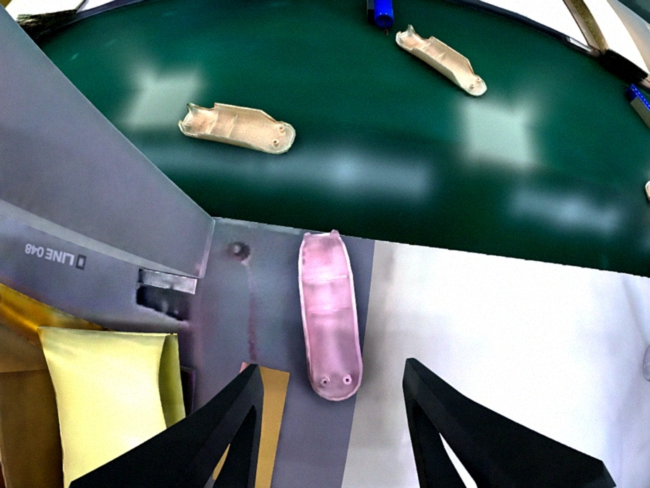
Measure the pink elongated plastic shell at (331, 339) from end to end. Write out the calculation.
Physical size ~ 9.5 cm
Endpoints: (321, 233), (338, 400)
Size in pixels = sqrt((338 - 321)**2 + (400 - 233)**2) = 168 px
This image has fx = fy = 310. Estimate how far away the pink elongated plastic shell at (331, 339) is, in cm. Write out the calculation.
Depth = focal length * physical size / size in pixels = 310 * 9.5 / 168 = 17.5 cm
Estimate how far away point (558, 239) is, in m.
0.194
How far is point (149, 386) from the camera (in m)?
0.130
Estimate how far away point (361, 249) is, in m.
0.181
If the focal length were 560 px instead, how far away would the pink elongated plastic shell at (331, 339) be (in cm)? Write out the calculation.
Depth = focal length * physical size / size in pixels = 560 * 9.5 / 168 = 31.7 cm
